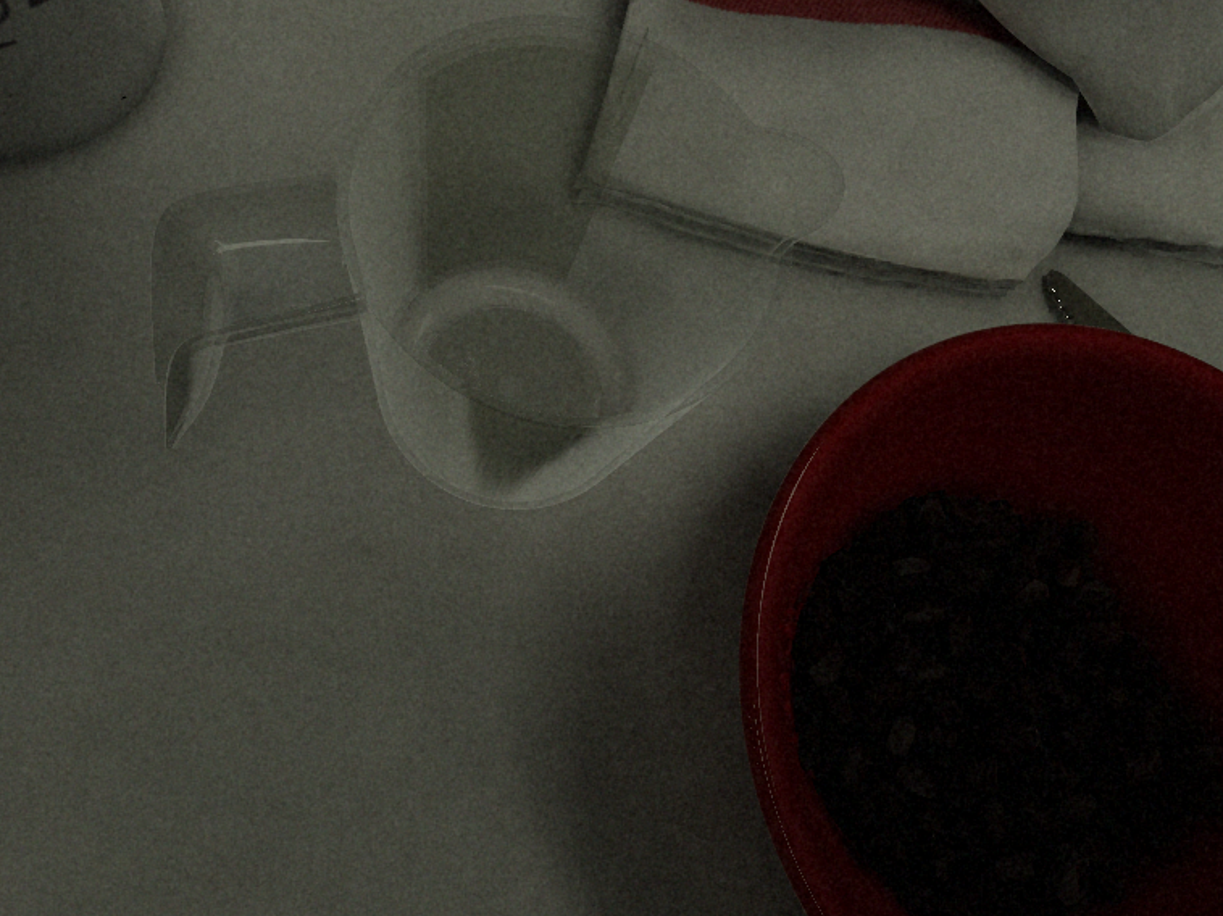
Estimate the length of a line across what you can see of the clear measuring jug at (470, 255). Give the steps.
Real size ≈ 8.2 cm
Edges: (371, 96), (608, 475)
Size in pixels = √((608 − 371)² + (475 − 96)²) = 447 px
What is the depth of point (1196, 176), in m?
0.282
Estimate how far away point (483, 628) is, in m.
0.219
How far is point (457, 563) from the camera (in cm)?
22.2
